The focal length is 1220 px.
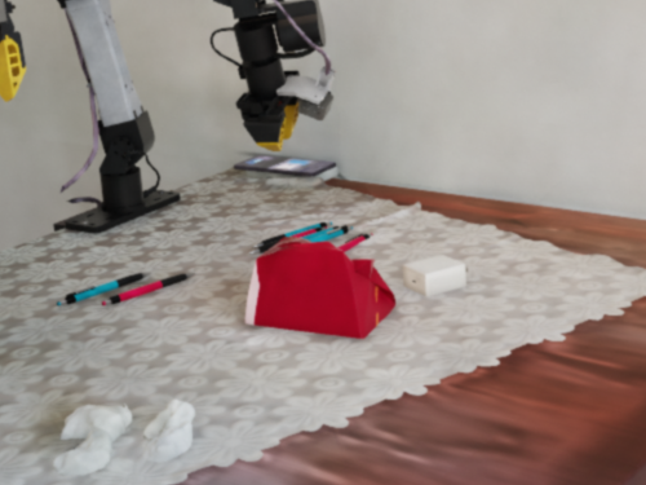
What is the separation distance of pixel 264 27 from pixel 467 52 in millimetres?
309

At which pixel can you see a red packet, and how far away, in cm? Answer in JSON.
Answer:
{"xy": [328, 290], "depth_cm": 137.0}

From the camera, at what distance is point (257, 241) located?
1706 millimetres

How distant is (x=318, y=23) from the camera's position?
1.726 m

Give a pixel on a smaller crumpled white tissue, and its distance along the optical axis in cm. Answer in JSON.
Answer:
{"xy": [169, 423], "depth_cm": 113.7}

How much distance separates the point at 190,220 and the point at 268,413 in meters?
0.691

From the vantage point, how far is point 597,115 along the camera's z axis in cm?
171.9

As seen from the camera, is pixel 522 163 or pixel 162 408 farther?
pixel 522 163

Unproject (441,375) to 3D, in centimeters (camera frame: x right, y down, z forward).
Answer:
(11.9, 13.4, 124.1)

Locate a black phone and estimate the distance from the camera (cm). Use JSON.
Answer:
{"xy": [259, 163], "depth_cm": 204.1}

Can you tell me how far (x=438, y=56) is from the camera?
1846mm

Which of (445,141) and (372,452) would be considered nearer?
(372,452)

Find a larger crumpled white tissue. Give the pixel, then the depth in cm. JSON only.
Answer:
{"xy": [79, 461], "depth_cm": 108.6}

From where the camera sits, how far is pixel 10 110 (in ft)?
8.132

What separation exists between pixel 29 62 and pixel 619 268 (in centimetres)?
136.0

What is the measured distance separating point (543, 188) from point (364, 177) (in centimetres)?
31.9

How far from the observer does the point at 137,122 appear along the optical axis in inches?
70.78

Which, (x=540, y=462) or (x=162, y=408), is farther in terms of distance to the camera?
(x=162, y=408)

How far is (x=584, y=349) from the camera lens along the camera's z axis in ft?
4.219

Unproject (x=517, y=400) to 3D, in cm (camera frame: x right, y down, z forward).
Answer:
(18.5, 15.1, 118.0)

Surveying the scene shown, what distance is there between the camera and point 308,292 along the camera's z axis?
1.380 m
